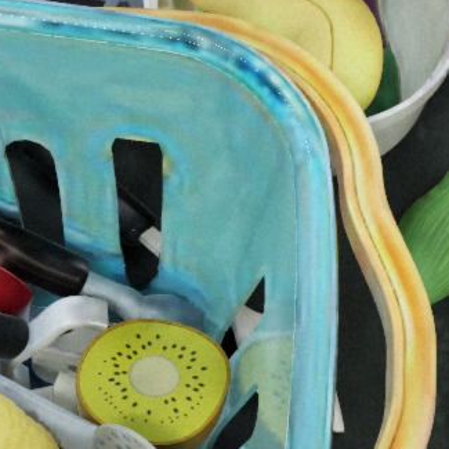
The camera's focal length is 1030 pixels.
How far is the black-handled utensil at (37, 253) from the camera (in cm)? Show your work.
Physical size ≈ 1.6 cm
Edge pixels: (24, 282), (45, 237)
Size in pixels = √((45 - 24)² + (282 - 237)²) = 50 px
Depth = focal length · physical size / size in pixels = 1030 · 1.6 / 50 = 33.0 cm
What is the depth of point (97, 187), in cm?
31.9
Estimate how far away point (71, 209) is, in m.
0.328
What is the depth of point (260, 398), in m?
0.273
